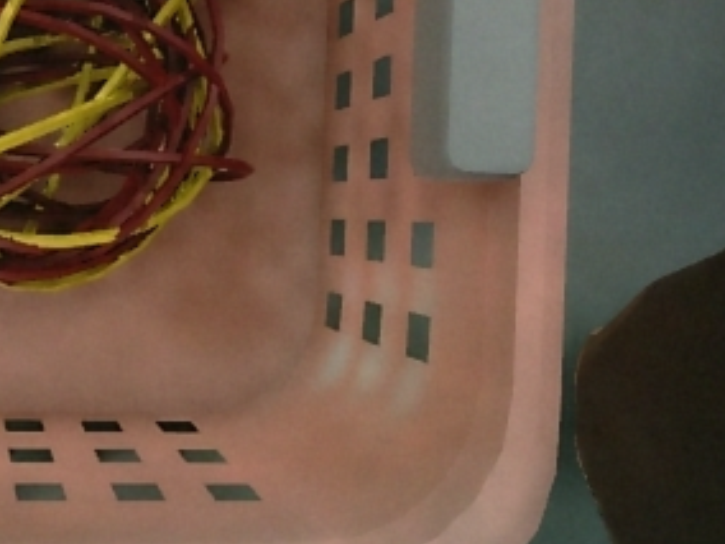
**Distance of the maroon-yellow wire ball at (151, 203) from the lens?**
The range from the camera to the maroon-yellow wire ball at (151, 203) is 177 mm.

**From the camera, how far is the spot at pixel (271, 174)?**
From the lens, the spot at pixel (271, 174) is about 221 mm away.

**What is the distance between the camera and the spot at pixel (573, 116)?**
The camera sees the spot at pixel (573, 116) at a depth of 246 mm.

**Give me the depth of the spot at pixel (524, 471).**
The spot at pixel (524, 471) has a depth from the camera of 153 mm.

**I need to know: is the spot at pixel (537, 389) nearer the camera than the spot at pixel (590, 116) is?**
Yep

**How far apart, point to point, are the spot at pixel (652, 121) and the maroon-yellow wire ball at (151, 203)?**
A straight line from the spot at pixel (652, 121) to the maroon-yellow wire ball at (151, 203) would be 131 mm long.

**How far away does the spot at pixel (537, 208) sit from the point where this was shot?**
The spot at pixel (537, 208) is at a depth of 152 mm.

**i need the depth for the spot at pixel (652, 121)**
The photo places the spot at pixel (652, 121) at a depth of 253 mm.

